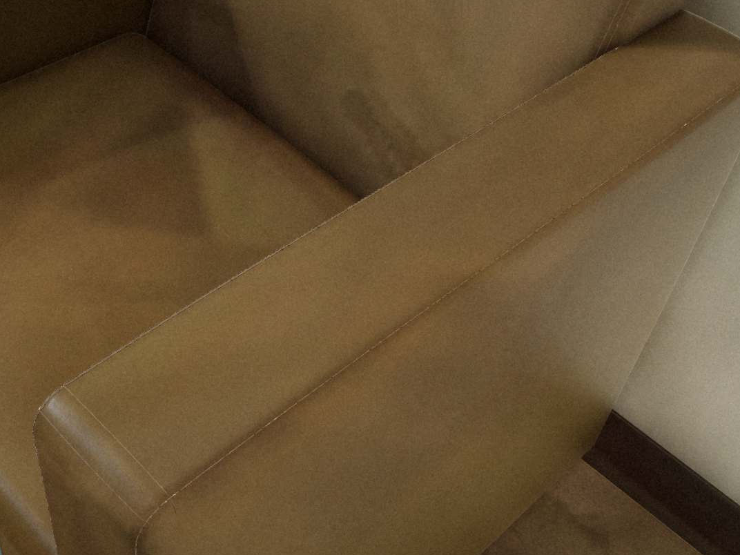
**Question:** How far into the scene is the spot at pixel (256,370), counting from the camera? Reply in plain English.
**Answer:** The z-distance from the camera to the spot at pixel (256,370) is 620 mm.

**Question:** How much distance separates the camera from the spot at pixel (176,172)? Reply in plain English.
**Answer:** Along the camera's viewing axis, the spot at pixel (176,172) is 1068 mm out.

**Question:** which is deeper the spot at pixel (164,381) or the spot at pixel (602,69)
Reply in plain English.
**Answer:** Of the spot at pixel (164,381) and the spot at pixel (602,69), the one with the larger depth is the spot at pixel (602,69).

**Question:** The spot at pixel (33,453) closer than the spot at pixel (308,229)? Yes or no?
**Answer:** yes

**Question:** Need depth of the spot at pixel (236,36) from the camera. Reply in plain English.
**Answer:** The spot at pixel (236,36) has a depth from the camera of 1167 mm.

